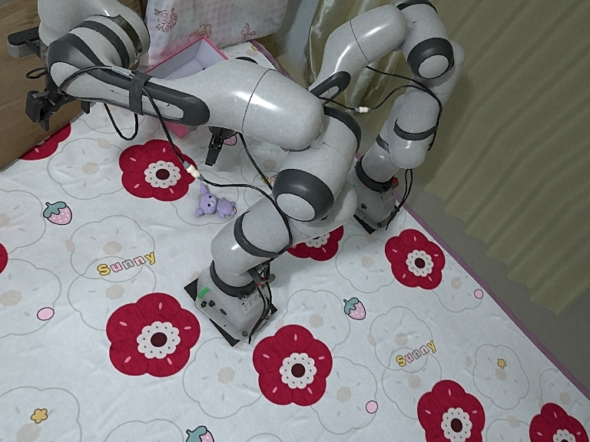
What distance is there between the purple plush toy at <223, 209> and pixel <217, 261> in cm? 46.7 centimetres.
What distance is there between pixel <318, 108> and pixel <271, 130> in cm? 8.0 centimetres.
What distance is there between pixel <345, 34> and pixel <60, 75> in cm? 66.2 centimetres.
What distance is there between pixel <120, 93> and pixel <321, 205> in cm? 34.9 centimetres.
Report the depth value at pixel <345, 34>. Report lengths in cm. 121.2 centimetres.
